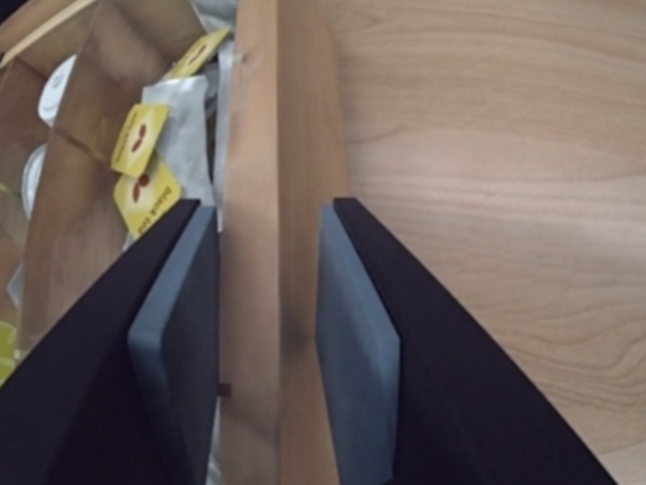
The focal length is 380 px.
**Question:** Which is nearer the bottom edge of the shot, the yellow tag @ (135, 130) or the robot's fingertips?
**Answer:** the robot's fingertips

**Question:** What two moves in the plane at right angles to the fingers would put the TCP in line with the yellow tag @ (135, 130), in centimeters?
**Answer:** left by 4.5 cm, up by 2.2 cm

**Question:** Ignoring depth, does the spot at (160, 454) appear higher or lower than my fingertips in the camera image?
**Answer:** lower

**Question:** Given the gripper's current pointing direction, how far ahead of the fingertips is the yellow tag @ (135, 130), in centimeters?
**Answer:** 6.3 cm

